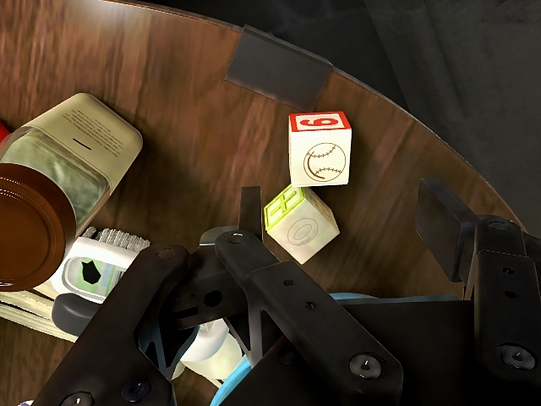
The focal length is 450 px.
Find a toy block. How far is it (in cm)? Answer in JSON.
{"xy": [304, 233], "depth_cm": 24.2}
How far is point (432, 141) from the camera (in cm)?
25.2
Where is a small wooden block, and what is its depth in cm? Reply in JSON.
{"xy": [315, 161], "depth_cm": 22.3}
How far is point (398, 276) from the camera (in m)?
0.291
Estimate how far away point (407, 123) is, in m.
0.247
